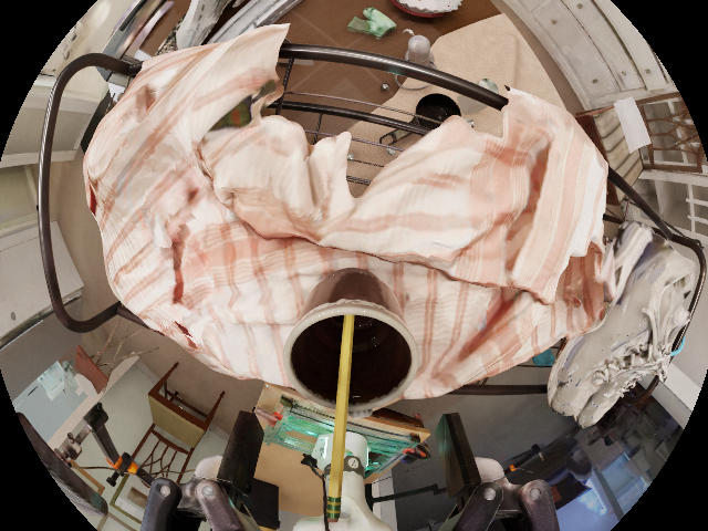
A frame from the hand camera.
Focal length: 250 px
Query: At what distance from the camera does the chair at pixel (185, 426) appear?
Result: approx. 123.2 cm
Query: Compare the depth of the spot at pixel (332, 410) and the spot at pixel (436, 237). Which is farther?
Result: the spot at pixel (332, 410)
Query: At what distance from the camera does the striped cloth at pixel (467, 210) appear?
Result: approx. 15.9 cm
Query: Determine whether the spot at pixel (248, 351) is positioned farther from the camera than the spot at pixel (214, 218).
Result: yes
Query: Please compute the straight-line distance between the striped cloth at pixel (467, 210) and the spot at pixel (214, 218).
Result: approx. 19.2 cm
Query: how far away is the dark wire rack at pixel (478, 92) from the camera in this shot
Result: approx. 15.3 cm
